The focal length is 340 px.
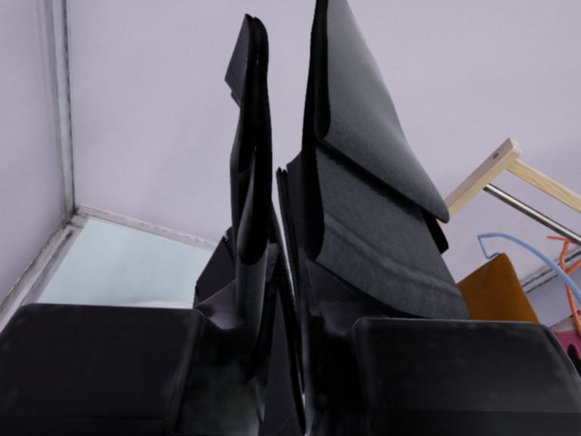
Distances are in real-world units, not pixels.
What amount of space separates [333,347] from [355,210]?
0.114ft

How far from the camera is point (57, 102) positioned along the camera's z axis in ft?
1.93

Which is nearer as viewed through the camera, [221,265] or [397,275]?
[397,275]

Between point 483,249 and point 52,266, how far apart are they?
85.6 cm

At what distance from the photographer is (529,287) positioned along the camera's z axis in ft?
3.04

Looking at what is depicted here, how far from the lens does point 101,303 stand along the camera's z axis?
0.67m

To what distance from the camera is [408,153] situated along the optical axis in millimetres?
129

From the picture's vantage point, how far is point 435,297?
8.0cm

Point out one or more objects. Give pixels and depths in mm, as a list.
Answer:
- orange hanger [561,256]: 597 mm
- blue hanger [574,291]: 463 mm
- wooden clothes rack [496,161]: 344 mm

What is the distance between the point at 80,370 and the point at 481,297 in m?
0.64

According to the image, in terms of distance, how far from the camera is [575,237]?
0.38 metres

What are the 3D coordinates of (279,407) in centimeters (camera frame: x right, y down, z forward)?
(-0.7, 11.6, 20.6)

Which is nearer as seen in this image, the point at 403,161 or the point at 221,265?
the point at 403,161

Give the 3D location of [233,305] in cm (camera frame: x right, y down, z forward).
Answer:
(-1.4, 2.1, 8.1)

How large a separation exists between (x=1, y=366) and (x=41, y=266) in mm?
807

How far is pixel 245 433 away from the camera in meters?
0.08

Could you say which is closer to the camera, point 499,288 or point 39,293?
point 499,288

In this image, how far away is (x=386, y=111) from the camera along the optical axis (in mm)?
152
